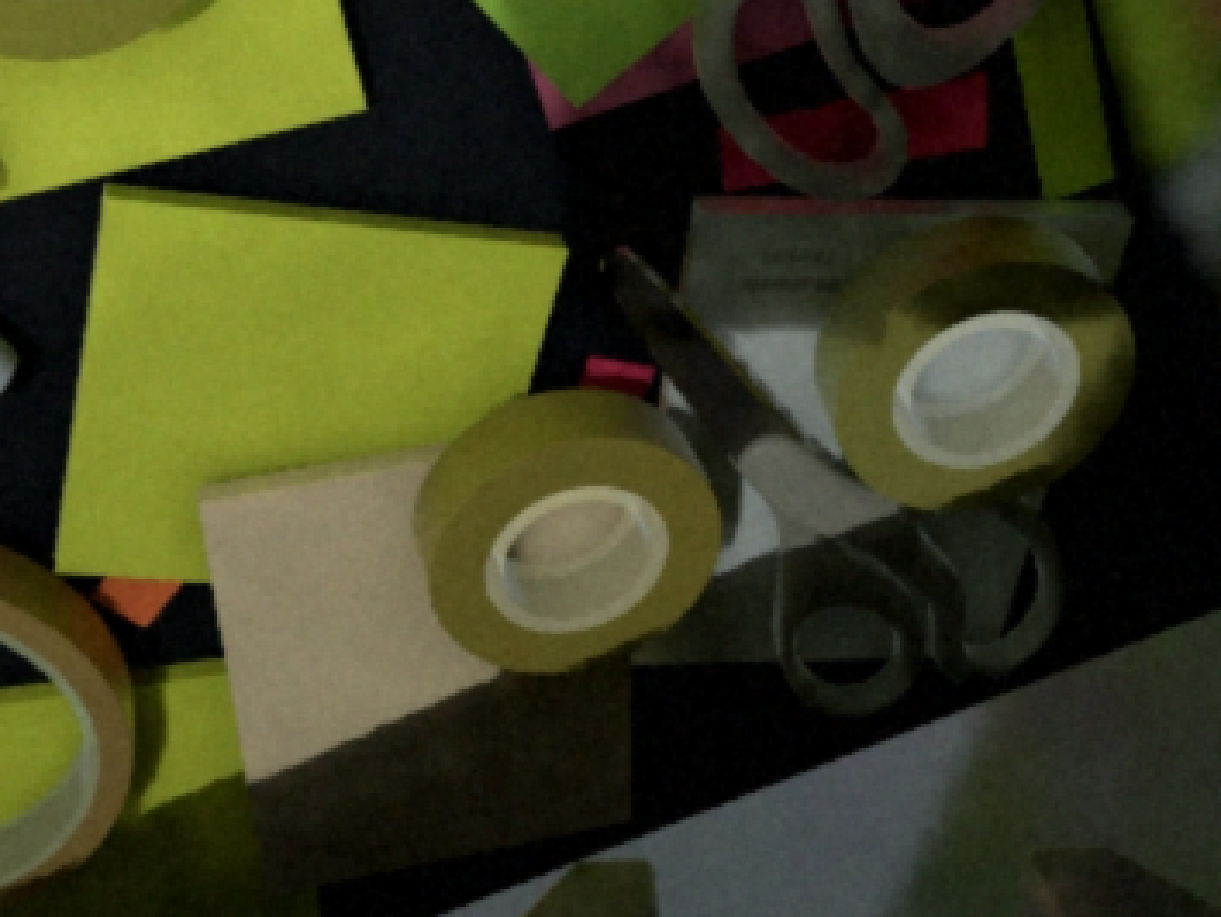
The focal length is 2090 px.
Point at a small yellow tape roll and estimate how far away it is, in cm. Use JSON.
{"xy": [898, 287], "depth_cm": 34.8}
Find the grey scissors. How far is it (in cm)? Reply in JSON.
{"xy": [777, 456], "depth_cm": 37.1}
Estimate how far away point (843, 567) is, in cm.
39.0
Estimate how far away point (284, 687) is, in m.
0.386
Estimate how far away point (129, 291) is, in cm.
33.9
